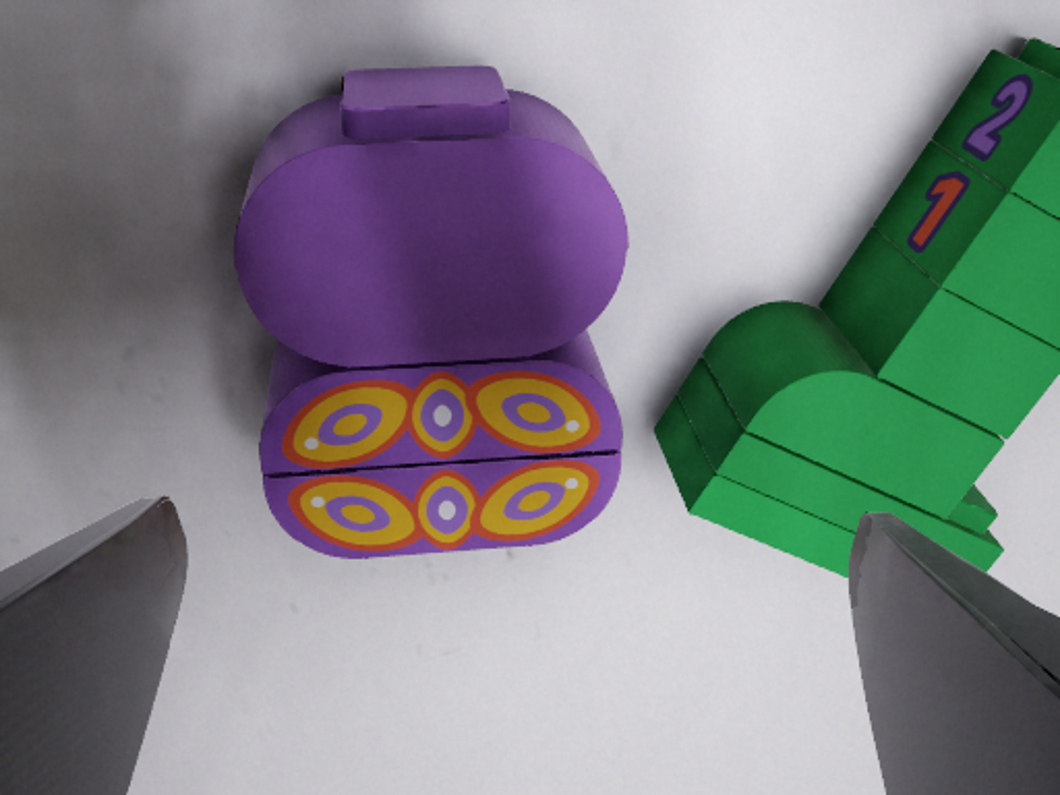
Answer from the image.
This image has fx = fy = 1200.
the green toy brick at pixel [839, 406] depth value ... 8.5 inches.
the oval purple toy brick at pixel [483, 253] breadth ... 2.4 inches.
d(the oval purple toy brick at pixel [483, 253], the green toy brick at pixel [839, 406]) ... 2.8 inches.
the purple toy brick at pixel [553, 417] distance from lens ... 8.3 inches.
